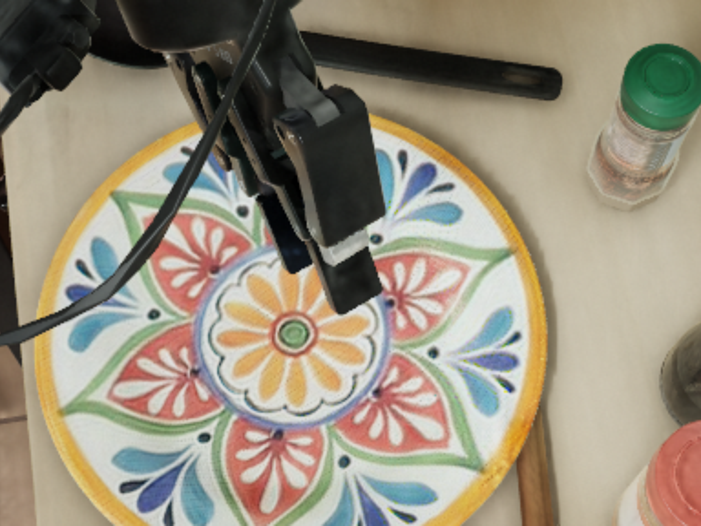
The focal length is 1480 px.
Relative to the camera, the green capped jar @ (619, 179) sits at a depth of 78.3 cm.
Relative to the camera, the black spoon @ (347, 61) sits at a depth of 84.0 cm.
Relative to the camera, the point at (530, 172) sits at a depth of 82.9 cm.
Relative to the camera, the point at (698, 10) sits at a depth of 86.9 cm.
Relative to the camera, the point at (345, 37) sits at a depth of 86.0 cm.
